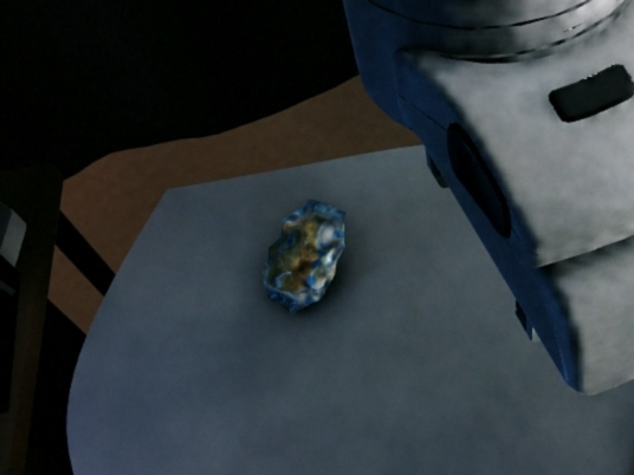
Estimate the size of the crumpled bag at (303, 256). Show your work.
Actual span: about 7.4 cm
Endpoints: (280, 304), (329, 205)
Apparent span = sqrt((329 - 280)^2 + (304 - 205)^2) = 110 px
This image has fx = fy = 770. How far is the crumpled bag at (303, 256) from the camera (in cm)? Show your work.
Distance from the camera = focal length * actual span / apparent span = 770 * 7.4 / 110 = 51.8 cm
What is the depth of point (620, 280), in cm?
21.3
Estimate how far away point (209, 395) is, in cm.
48.1
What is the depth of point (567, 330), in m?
0.22
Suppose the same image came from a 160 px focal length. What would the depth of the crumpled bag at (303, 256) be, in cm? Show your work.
Distance from the camera = focal length * actual span / apparent span = 160 * 7.4 / 110 = 10.8 cm
